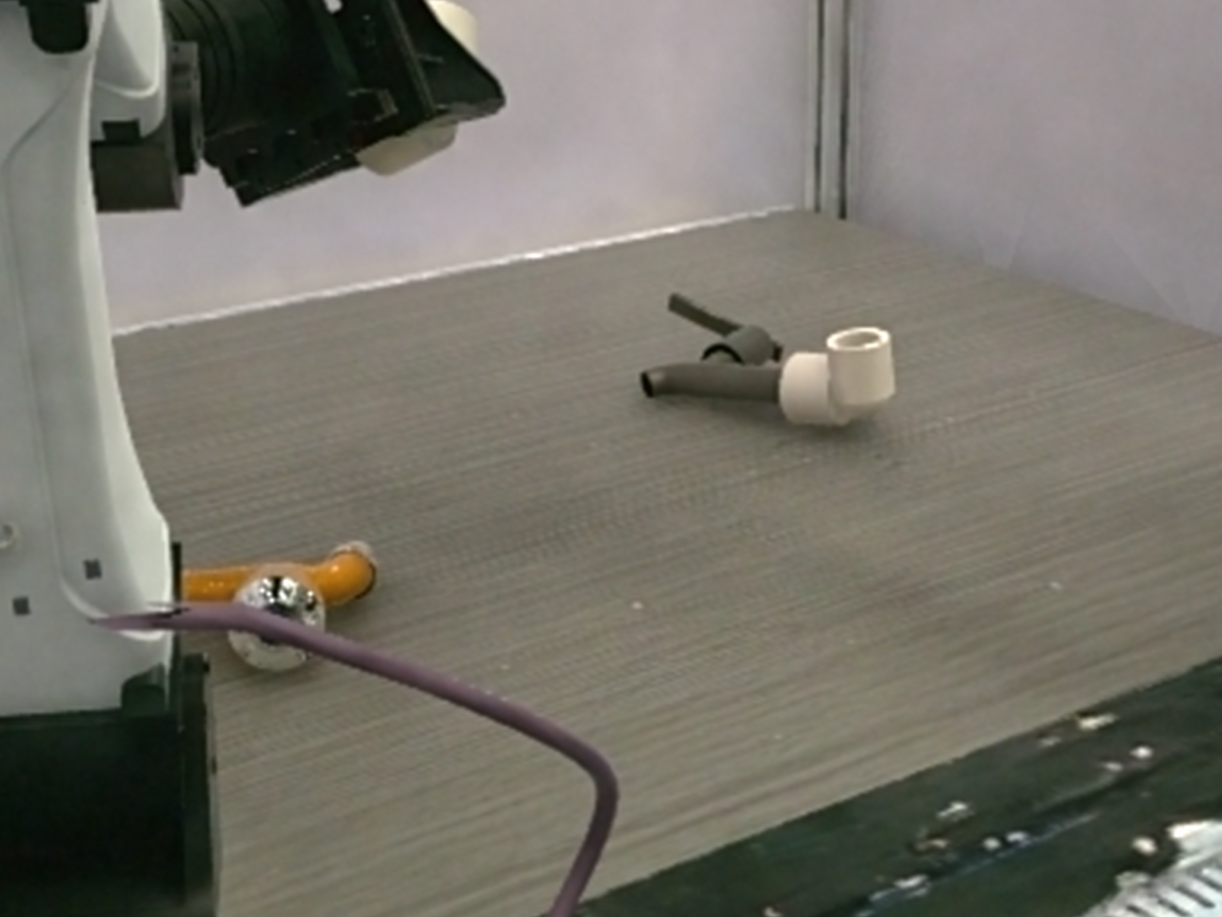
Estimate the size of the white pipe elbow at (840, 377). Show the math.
Physical span ≈ 6.0 cm
Edges: (782, 377), (894, 377)
Span in the image = 894 − 782 = 112 px
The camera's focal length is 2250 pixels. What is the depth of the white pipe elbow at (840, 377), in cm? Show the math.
Depth = focal length × physical span ÷ span in the image = 2250 × 6.0 ÷ 112 = 120.5 cm
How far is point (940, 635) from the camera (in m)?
0.956
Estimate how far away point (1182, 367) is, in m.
1.304
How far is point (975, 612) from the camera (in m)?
0.978
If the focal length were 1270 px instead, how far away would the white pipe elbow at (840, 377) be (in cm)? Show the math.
Depth = focal length × physical span ÷ span in the image = 1270 × 6.0 ÷ 112 = 68.0 cm
